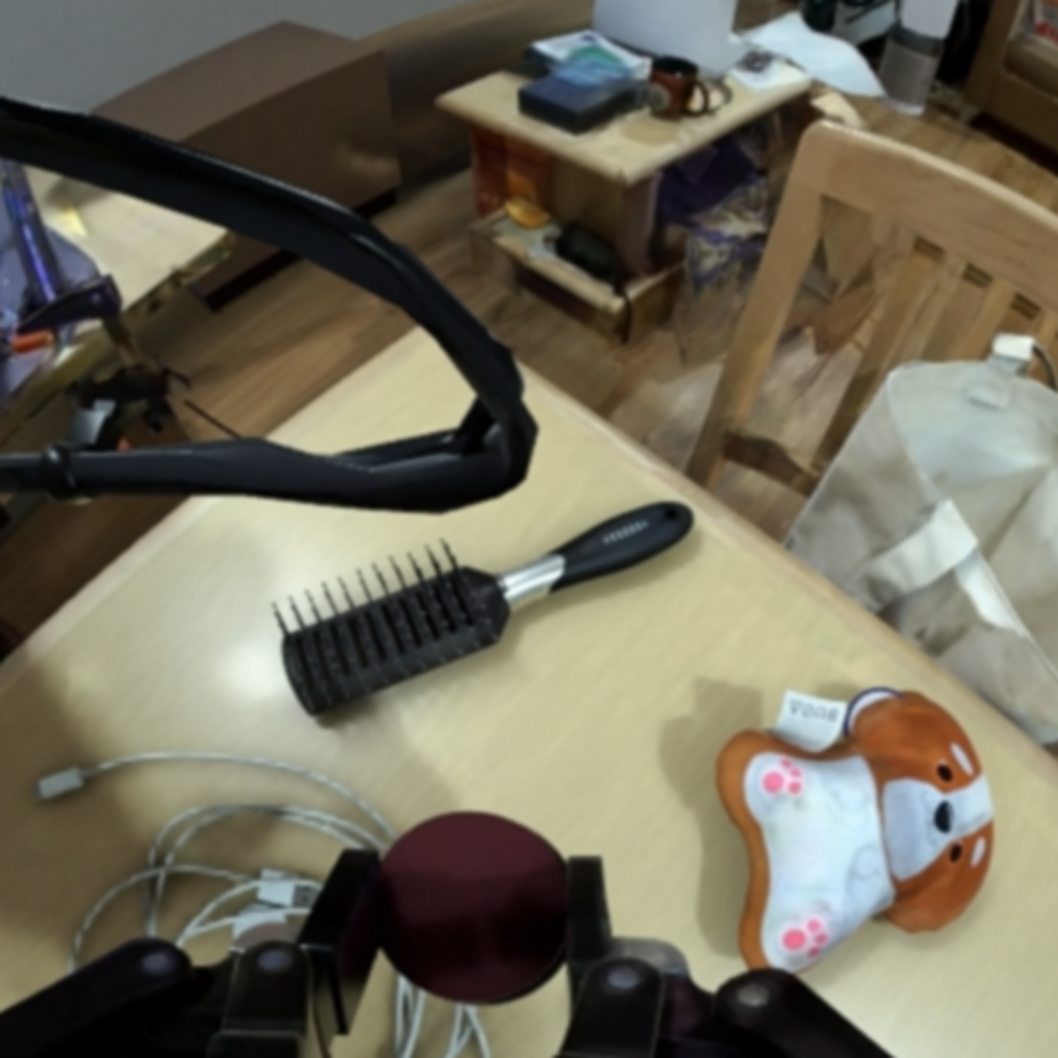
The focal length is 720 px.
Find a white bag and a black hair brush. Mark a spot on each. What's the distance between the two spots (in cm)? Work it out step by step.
White bag: at (1020, 495), depth ≈ 50.0 cm
Black hair brush: at (304, 661), depth ≈ 33.6 cm
Offset in the image plane ≈ 51.5 cm
Depth offset = 50.0 − 33.6 = 16.4 cm
Distance = √(offset in the image plane² + depth offset²) = √(51.5² + 16.4²) = 54.0 cm
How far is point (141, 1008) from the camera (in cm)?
7.3
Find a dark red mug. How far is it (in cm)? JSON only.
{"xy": [675, 81], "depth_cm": 118.3}
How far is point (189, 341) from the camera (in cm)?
154.9
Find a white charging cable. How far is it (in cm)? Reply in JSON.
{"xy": [67, 778], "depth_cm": 29.6}
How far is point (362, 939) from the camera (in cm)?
11.3
